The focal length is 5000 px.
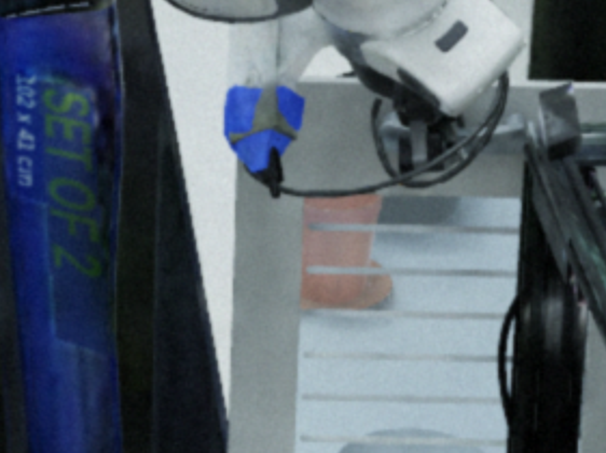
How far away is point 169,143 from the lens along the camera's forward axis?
13.876 feet

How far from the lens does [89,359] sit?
4.10m

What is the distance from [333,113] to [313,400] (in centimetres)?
21.2

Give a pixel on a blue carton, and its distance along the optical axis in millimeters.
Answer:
(29, 111), 3976 millimeters

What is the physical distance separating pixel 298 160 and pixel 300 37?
203 mm

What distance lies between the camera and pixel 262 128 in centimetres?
294.6

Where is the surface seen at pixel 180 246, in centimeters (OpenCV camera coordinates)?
(-10.5, 1.8, 427.2)

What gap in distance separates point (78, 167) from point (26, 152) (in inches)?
1.75

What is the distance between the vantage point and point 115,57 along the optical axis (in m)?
3.97

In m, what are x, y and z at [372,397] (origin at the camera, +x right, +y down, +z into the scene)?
(0.045, 0.111, 3.249)

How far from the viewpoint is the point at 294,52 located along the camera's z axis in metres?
2.96

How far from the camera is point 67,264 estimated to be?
4.05 m

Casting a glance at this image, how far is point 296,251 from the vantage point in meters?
3.19

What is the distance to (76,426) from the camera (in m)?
4.13

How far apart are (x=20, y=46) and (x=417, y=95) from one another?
1.00 m
